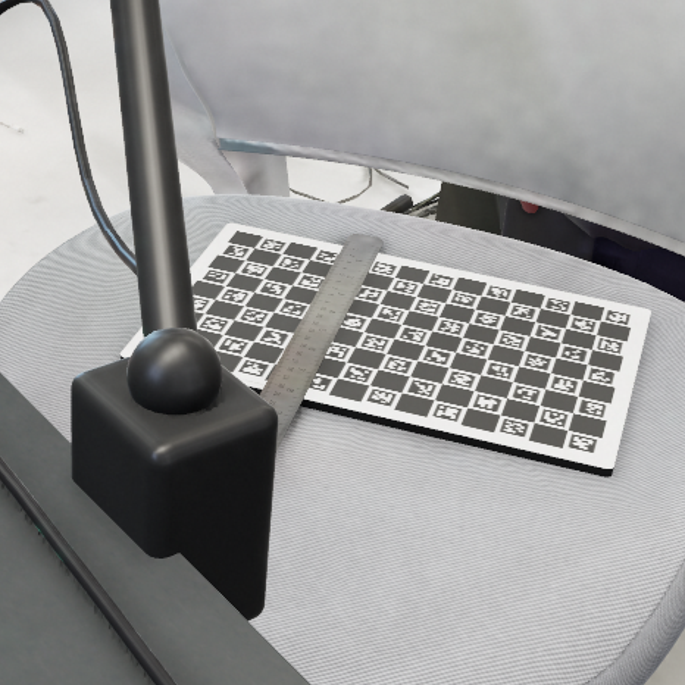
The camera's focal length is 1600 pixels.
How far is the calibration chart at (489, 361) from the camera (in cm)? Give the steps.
Actual span ≈ 18.5 cm
Edges: (341, 327), (631, 394)
Apparent span = √((631 - 341)² + (394 - 327)²) = 298 px
Depth = focal length × actual span / apparent span = 1600 × 18.5 / 298 = 99.3 cm
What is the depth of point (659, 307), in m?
1.079
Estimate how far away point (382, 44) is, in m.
1.104
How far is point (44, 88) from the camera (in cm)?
242.9
